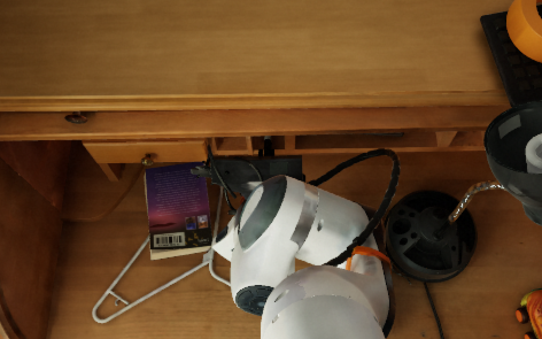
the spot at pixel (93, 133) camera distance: 0.870 m
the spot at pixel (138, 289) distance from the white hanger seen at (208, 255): 0.144 m
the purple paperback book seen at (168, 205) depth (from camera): 1.085 m
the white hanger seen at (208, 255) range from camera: 1.164 m
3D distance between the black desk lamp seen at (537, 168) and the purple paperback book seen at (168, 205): 0.625 m
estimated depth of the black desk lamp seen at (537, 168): 0.712 m
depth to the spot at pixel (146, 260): 1.169 m
